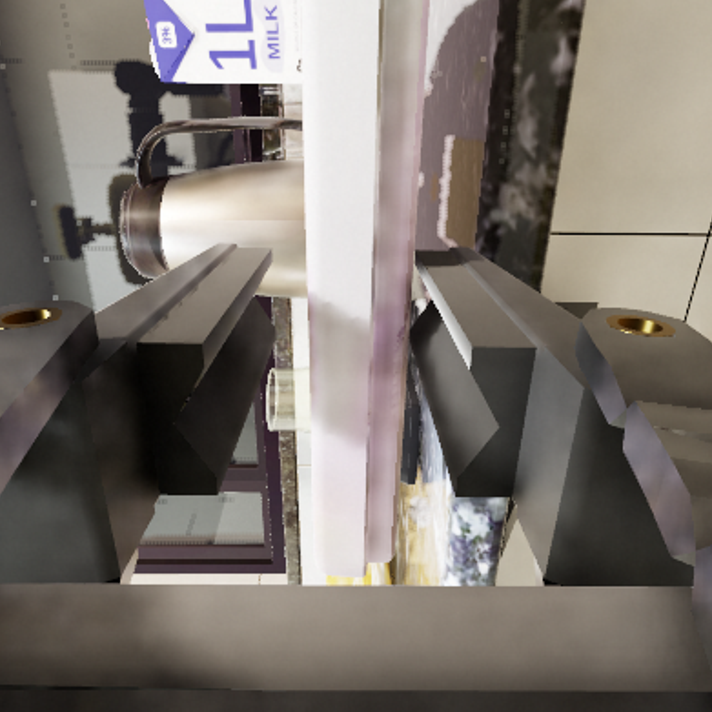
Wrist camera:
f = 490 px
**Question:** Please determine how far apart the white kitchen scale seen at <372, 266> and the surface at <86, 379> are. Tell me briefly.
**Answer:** Roughly 5.4 cm.

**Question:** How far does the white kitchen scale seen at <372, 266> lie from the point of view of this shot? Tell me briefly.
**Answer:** About 8.8 cm.

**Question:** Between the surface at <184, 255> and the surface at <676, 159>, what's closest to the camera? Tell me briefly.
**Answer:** The surface at <184, 255>, I think.

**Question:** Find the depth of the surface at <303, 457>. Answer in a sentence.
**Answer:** It's 69.2 cm away.

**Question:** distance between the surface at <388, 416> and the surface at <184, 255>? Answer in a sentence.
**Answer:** I'd say 39.0 cm.

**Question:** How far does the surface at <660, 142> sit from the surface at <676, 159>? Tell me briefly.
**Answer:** ~2.8 cm

